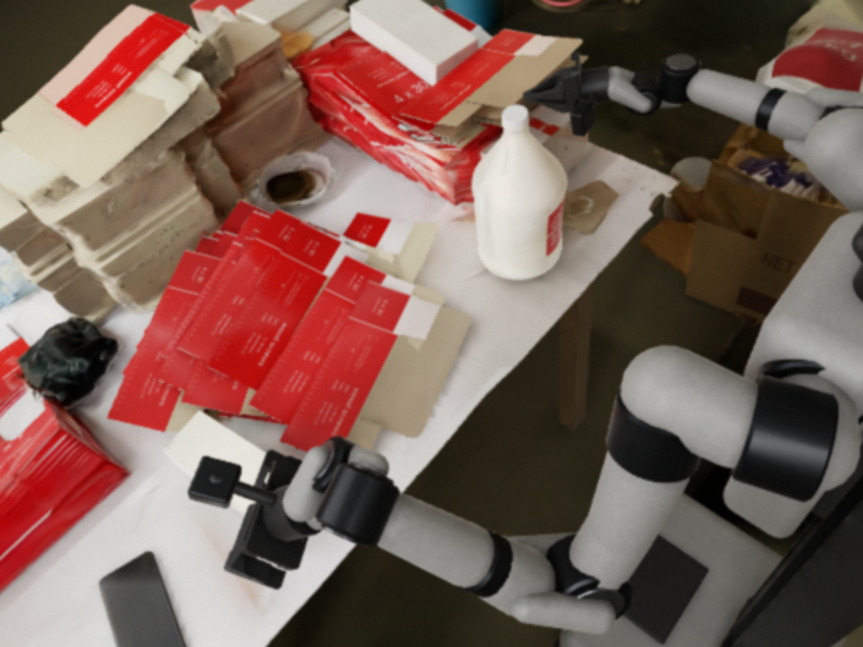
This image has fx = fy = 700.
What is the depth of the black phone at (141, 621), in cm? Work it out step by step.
Physical size: about 8.4 cm
Opposite edges: (111, 632), (173, 610)
Size in pixels = sqrt((173 - 111)^2 + (632 - 610)^2) = 66 px
Depth = focal length * physical size / size in pixels = 700 * 8.4 / 66 = 89.1 cm
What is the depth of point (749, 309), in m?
2.138
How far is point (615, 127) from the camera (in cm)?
279.6
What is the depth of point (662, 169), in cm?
262.0
